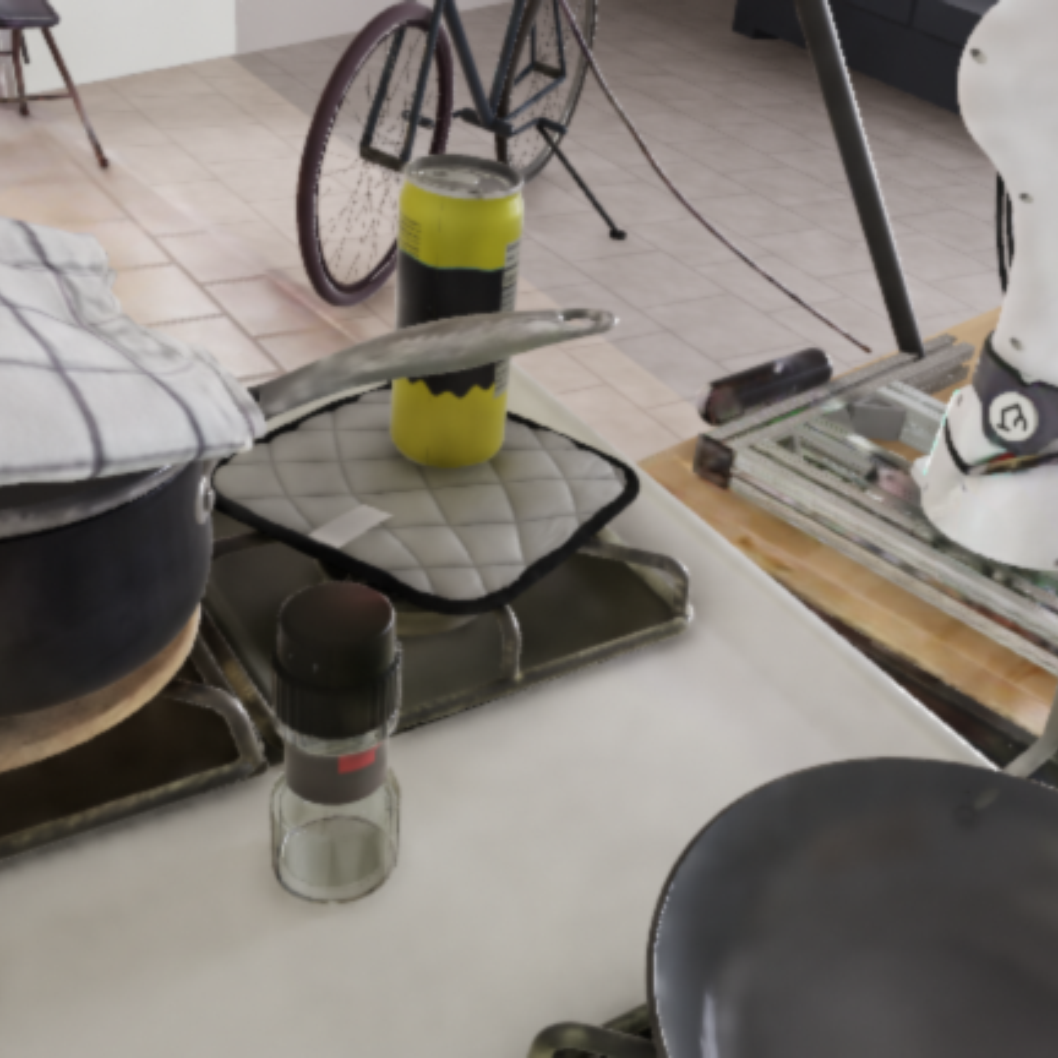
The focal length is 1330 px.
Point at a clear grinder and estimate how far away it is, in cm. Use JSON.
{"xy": [336, 829], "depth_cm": 46.8}
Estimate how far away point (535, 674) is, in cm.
60.4
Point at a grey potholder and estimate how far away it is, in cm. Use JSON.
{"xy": [317, 466], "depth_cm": 65.0}
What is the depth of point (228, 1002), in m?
0.45
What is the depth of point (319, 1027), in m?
0.45
